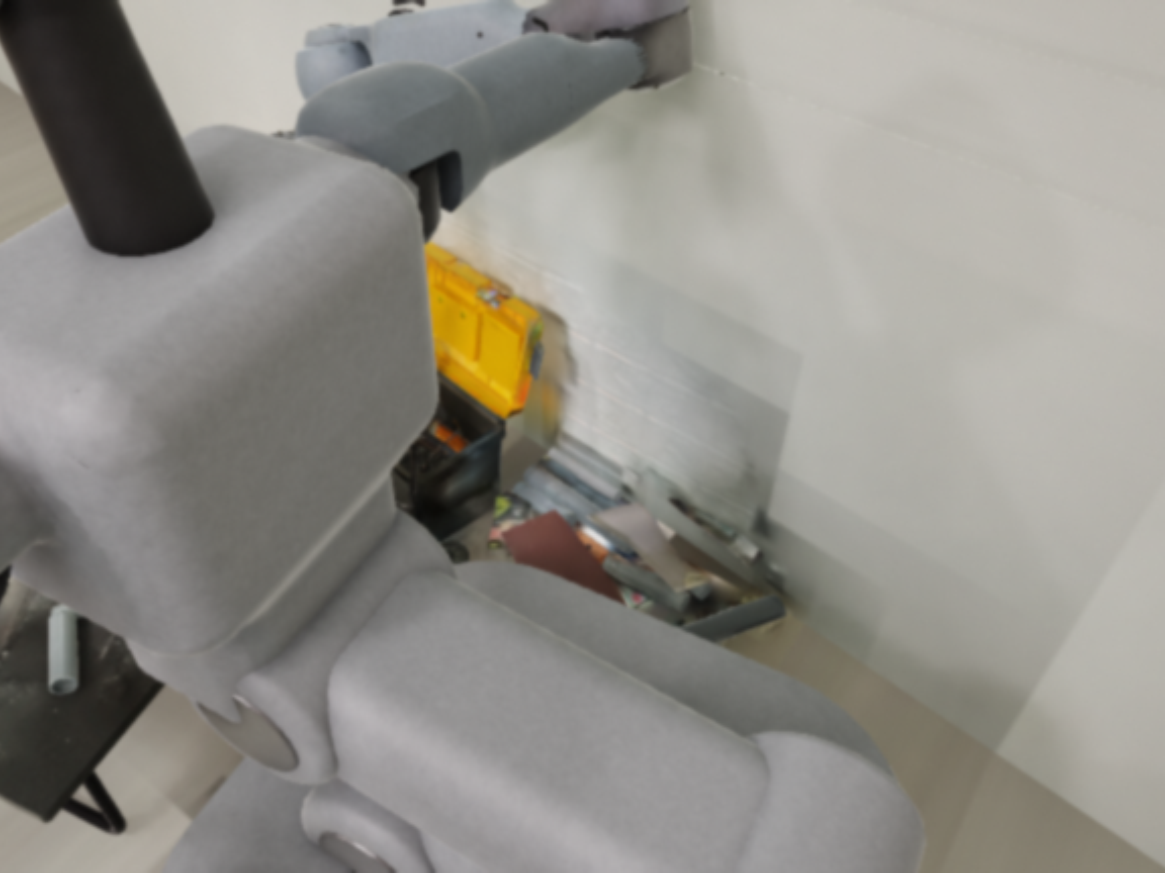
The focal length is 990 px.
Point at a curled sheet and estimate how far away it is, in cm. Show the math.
Location: (684, 576)
Opposite edges: (611, 507), (702, 583)
Span in pixels = sqrt((702 - 611)^2 + (583 - 507)^2) = 119 px
Physical span: about 17.5 cm
Depth = focal length * physical span / span in pixels = 990 * 17.5 / 119 = 145.6 cm
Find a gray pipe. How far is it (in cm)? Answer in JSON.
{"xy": [63, 675], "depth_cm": 99.1}
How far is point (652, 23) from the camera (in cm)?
89.9
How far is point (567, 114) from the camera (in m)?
0.843
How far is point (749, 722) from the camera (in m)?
0.933
